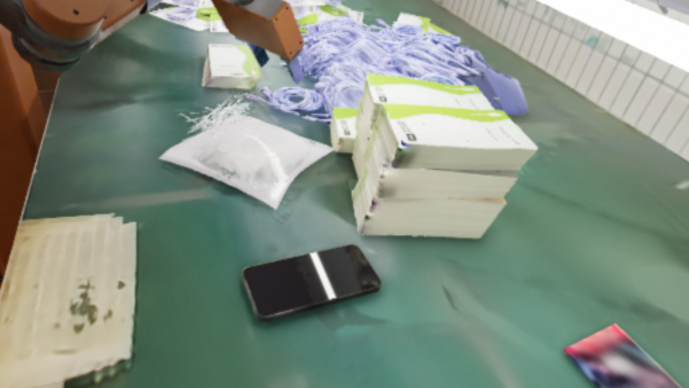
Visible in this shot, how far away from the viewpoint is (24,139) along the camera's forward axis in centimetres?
85.0

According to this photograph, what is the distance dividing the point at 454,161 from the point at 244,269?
0.290m

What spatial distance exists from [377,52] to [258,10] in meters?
0.353

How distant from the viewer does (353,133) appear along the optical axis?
0.778m

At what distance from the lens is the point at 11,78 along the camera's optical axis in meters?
0.789

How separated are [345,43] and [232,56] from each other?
26.5 centimetres

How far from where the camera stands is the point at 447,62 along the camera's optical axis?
0.908 metres

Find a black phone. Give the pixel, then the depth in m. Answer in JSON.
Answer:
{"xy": [347, 269], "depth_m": 0.558}

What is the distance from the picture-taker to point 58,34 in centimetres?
39.4

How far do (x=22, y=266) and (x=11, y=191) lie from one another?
0.507 m

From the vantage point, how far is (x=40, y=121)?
0.919 metres

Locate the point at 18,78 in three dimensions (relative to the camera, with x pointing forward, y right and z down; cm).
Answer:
(81.3, -58.4, -20.7)

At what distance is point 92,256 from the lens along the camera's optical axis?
53.2cm

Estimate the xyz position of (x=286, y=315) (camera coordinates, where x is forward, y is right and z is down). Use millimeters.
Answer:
(497, -63, 134)

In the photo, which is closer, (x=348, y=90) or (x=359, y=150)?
(x=359, y=150)

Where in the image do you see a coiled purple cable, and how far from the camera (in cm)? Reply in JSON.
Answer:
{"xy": [303, 92], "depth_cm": 90.9}

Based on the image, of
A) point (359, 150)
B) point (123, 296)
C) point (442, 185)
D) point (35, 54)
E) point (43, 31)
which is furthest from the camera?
point (359, 150)

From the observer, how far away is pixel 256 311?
48.9 cm

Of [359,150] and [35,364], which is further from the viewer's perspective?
[359,150]
